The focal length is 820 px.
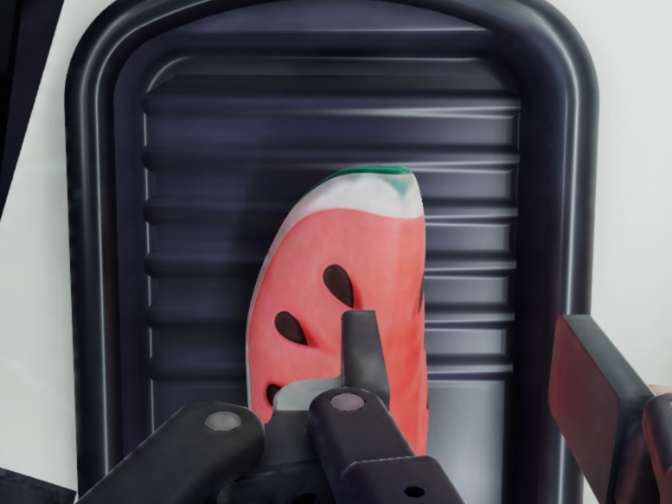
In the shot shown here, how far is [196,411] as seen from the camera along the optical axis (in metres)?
0.120

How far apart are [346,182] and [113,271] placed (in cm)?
7.7

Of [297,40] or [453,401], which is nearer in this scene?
[297,40]

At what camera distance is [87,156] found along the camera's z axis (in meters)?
0.232

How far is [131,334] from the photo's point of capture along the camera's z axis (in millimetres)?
256

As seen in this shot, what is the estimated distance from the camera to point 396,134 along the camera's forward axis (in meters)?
0.264

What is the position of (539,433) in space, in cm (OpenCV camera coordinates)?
(6.2, 5.6, 25.3)

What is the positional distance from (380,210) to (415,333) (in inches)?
1.42

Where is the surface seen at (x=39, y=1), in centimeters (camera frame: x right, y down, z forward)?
(-36.9, -31.2, 101.7)

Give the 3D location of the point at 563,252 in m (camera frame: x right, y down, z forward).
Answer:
(0.066, 0.000, 0.240)

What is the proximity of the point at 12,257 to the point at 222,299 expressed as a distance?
70 mm

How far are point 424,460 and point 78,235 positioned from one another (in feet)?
0.533

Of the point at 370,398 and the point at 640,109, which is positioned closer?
the point at 370,398

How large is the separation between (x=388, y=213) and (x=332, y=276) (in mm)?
23

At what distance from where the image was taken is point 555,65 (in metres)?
0.234

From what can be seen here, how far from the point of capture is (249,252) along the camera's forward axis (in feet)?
0.875

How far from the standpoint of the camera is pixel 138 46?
23.5 centimetres

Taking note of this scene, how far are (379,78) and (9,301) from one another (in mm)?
141

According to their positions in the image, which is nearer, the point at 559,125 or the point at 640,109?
the point at 559,125

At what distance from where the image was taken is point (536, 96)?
251 millimetres

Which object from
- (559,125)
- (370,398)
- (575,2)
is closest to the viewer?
(370,398)

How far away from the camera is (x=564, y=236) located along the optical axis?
239 millimetres

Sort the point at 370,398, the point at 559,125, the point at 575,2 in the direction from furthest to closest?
the point at 575,2 > the point at 559,125 > the point at 370,398
